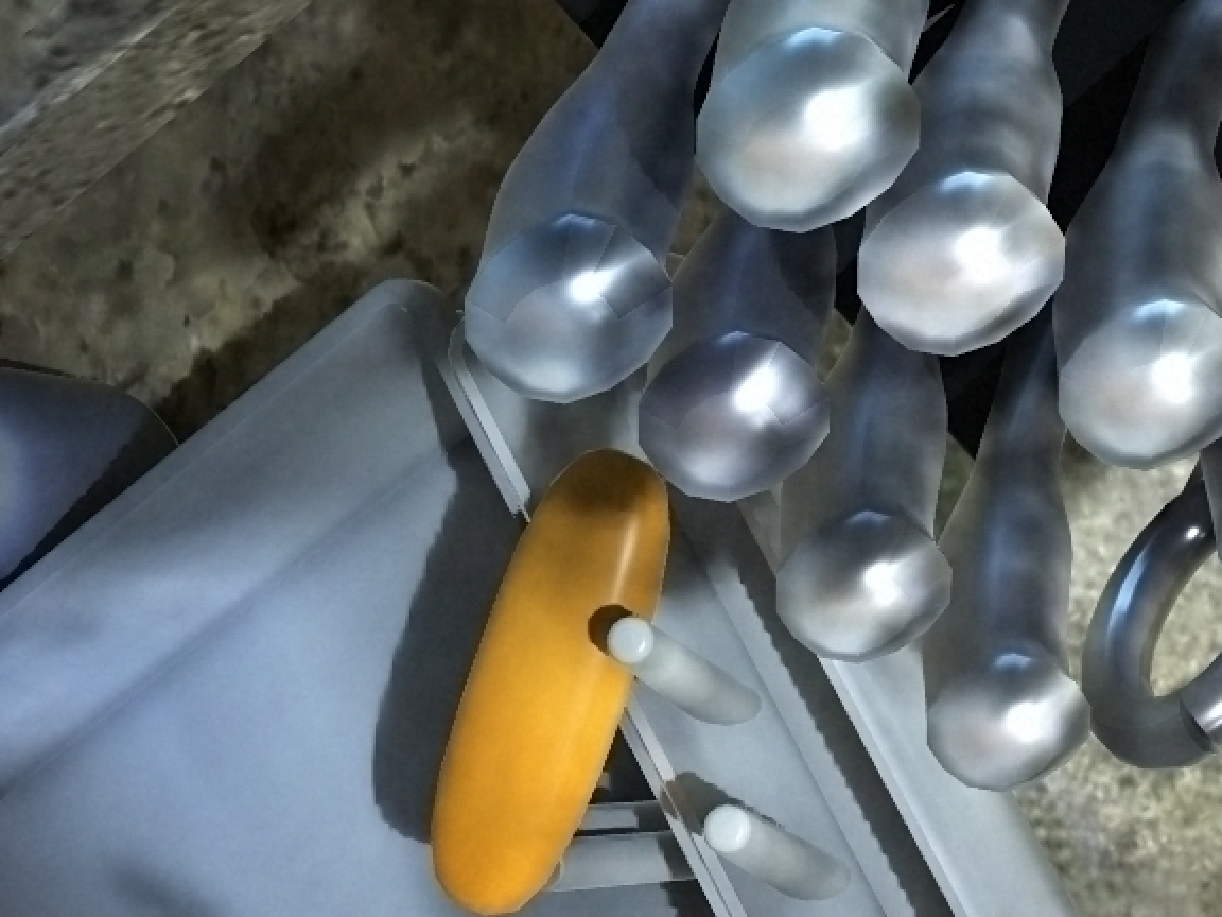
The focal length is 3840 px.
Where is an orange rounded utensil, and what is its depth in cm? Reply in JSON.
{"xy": [520, 673], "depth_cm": 71.4}
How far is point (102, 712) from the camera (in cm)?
87.1
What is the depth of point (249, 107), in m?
0.885
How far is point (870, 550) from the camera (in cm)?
48.6
